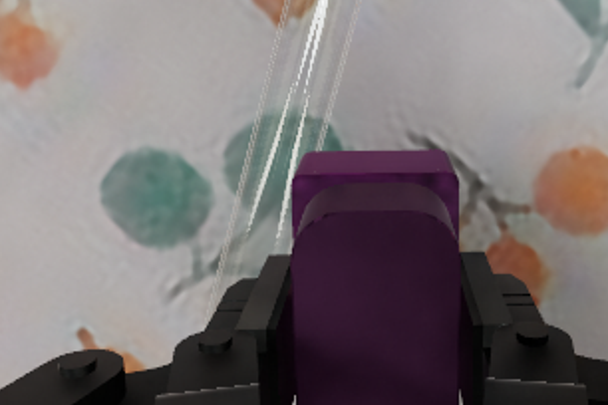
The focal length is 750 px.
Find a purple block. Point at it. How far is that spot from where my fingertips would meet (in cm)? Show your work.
Where the fingertips would meet: pixel (377, 309), depth ~ 15.1 cm
Purple block: pixel (346, 384), depth ~ 12.6 cm
Forward = object depth - fingertip depth = 12.6 - 15.1 = -2.5 cm
Right of the fingertips ~ -0.4 cm
Down from the fingertips ~ 0.7 cm
Total distance = sqrt(forward**2 + right**2 + down**2) = sqrt((-2.5)**2 + (-0.4)**2 + 0.7**2) = 2.6 cm
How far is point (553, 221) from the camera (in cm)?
22.6
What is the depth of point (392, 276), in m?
0.123
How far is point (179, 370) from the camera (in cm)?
10.4
